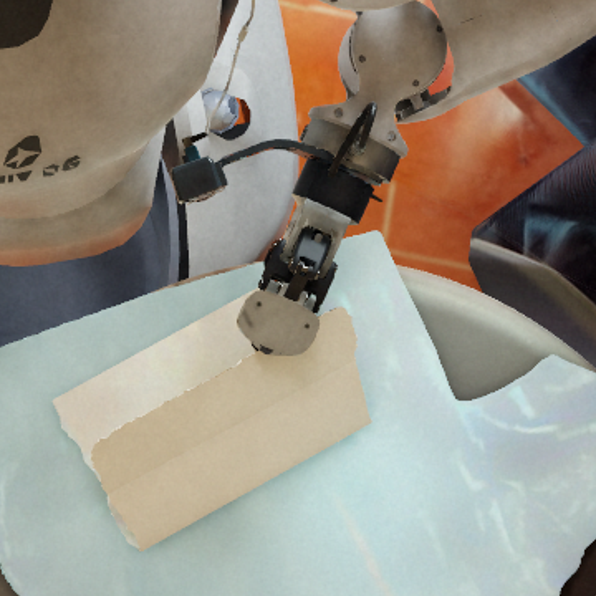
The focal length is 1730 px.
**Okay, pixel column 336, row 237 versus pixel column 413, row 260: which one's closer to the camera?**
Pixel column 336, row 237.

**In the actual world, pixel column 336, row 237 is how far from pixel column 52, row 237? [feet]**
Roughly 0.8 ft.

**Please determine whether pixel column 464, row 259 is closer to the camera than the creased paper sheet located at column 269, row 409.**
No.

